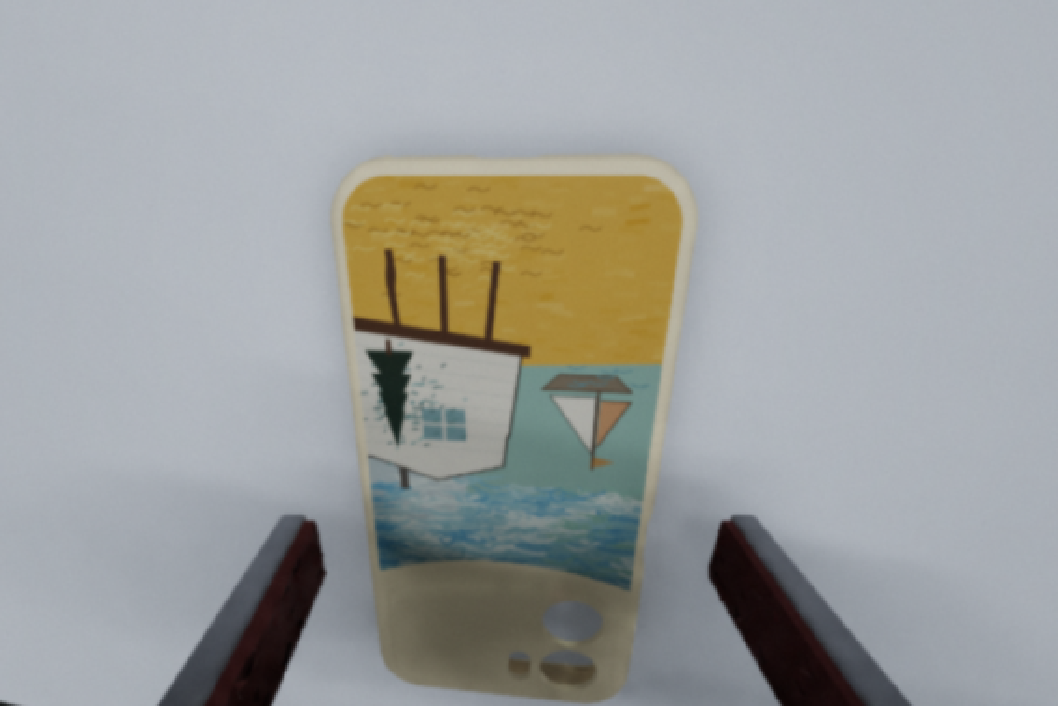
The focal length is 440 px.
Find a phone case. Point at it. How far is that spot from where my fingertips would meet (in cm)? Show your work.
Where the fingertips would meet: pixel (517, 547), depth ≈ 9.8 cm
Phone case: pixel (446, 312), depth ≈ 10.1 cm
Ahead = object depth - fingertip depth = 10.1 - 9.8 = 0.3 cm
Right of the fingertips ≈ -1.6 cm
Down from the fingertips ≈ -5.3 cm
Distance = sqrt(ahead^2 + right^2 + down^2) = sqrt(0.3^2 + (-1.6)^2 + (-5.3)^2) = 5.5 cm
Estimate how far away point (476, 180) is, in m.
0.091
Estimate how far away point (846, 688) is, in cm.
6.3
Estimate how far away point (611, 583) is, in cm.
12.3
